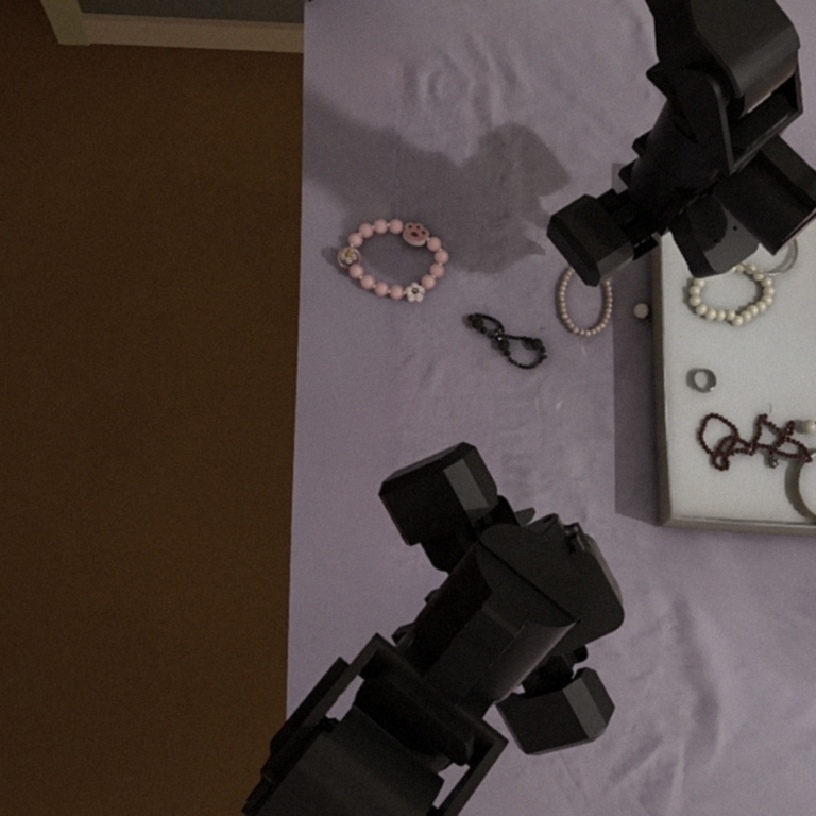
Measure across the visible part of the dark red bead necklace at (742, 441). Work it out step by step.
Actual size ≈ 9.3 cm
Endpoints: (700, 441), (799, 441)
Size in pixels = 799 − 700 = 99 px
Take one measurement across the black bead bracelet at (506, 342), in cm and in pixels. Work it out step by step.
Actual size ≈ 7.0 cm
Endpoints: (471, 326), (543, 359)
Size in pixels = √((543 − 471)² + (359 − 326)²) = 79 px
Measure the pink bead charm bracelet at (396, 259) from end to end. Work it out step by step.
Actual size ≈ 8.3 cm
Endpoints: (359, 229), (431, 287)
Size in pixels = √((431 − 359)² + (287 − 229)²) = 92 px
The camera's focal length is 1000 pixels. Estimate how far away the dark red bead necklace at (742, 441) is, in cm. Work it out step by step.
Distance = focal length × actual size / size in pixels = 1000 × 9.3 / 99 = 93.9 cm
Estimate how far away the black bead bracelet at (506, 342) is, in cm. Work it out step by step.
Distance = focal length × actual size / size in pixels = 1000 × 7.0 / 79 = 88.6 cm
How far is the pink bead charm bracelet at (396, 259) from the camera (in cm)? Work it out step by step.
Distance = focal length × actual size / size in pixels = 1000 × 8.3 / 92 = 90.2 cm
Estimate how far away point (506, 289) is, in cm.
90.3
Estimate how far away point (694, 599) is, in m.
0.848
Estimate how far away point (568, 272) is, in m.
0.911
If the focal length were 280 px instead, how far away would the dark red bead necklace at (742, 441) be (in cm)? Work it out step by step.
Distance = focal length × actual size / size in pixels = 280 × 9.3 / 99 = 26.3 cm
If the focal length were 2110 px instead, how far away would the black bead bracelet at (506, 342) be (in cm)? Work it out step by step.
Distance = focal length × actual size / size in pixels = 2110 × 7.0 / 79 = 187.0 cm
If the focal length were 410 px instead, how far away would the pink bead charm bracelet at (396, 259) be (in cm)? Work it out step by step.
Distance = focal length × actual size / size in pixels = 410 × 8.3 / 92 = 37.0 cm
